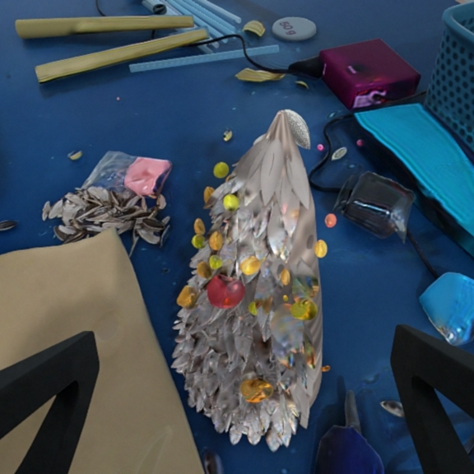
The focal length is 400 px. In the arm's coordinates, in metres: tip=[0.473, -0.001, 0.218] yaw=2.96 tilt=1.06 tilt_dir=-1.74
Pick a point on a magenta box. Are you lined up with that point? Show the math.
Magenta box: pixel (386, 71)
Going straight down, the gripper lands at: (247, 449)
Offset right in the picture ≈ 0.160 m
Offset up in the picture ≈ 0.386 m
Picture right, in the arm's axes = (cos(yaw), sin(yaw)) = (cos(2.96), sin(2.96)) = (-0.984, 0.181)
Picture up, in the arm's axes = (-sin(yaw), cos(yaw)) = (-0.181, -0.984)
Move = offset right · picture right + offset up · picture up = 0.160 · (-0.984, 0.181) + 0.386 · (-0.181, -0.984) = (-0.227, -0.351) m
New position = tip + move = (0.473, -0.001) + (-0.227, -0.351) = (0.246, -0.352) m
Length of the move = √((-0.227)² + (-0.351)²) = 0.418 m
Lined up (within 0.02 m)? 0.418 ≥ 0.02, so no
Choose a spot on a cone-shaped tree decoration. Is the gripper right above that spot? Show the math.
Cone-shaped tree decoration: pixel (244, 289)
Going straight down, the gripper lands at: (247, 449)
Offset right in the picture ≈ -0.001 m
Offset up in the picture ≈ 0.043 m
Picture right, in the arm's axes = (cos(yaw), sin(yaw)) = (cos(2.96), sin(2.96)) = (-0.984, 0.181)
Picture up, in the arm's axes = (-sin(yaw), cos(yaw)) = (-0.181, -0.984)
Move = offset right · picture right + offset up · picture up = -0.001 · (-0.984, 0.181) + 0.043 · (-0.181, -0.984) = (-0.007, -0.042) m
New position = tip + move = (0.473, -0.001) + (-0.007, -0.042) = (0.466, -0.043) m
Length of the move = √((-0.007)² + (-0.042)²) = 0.043 m
Lined up (within 0.02 m)? 0.043 ≥ 0.02, so no
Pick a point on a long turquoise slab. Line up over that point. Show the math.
Long turquoise slab: pixel (431, 181)
Going straight down, the gripper lands at: (247, 449)
Offset right in the picture ≈ 0.169 m
Offset up in the picture ≈ 0.216 m
Picture right, in the arm's axes = (cos(yaw), sin(yaw)) = (cos(2.96), sin(2.96)) = (-0.984, 0.181)
Picture up, in the arm's axes = (-sin(yaw), cos(yaw)) = (-0.181, -0.984)
Move = offset right · picture right + offset up · picture up = 0.169 · (-0.984, 0.181) + 0.216 · (-0.181, -0.984) = (-0.205, -0.182) m
New position = tip + move = (0.473, -0.001) + (-0.205, -0.182) = (0.268, -0.183) m
Length of the move = √((-0.205)² + (-0.182)²) = 0.274 m
Lined up before the move (within 0.02 m)? 0.274 ≥ 0.02, so no
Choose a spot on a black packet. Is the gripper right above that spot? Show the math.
Black packet: pixel (378, 194)
Going straight down, the gripper lands at: (247, 449)
Offset right in the picture ≈ 0.115 m
Offset up in the picture ≈ 0.195 m
Picture right, in the arm's axes = (cos(yaw), sin(yaw)) = (cos(2.96), sin(2.96)) = (-0.984, 0.181)
Picture up, in the arm's axes = (-sin(yaw), cos(yaw)) = (-0.181, -0.984)
Move = offset right · picture right + offset up · picture up = 0.115 · (-0.984, 0.181) + 0.195 · (-0.181, -0.984) = (-0.148, -0.171) m
New position = tip + move = (0.473, -0.001) + (-0.148, -0.171) = (0.325, -0.172) m
Length of the move = √((-0.148)² + (-0.171)²) = 0.226 m
Lined up (within 0.02 m)? 0.226 ≥ 0.02, so no
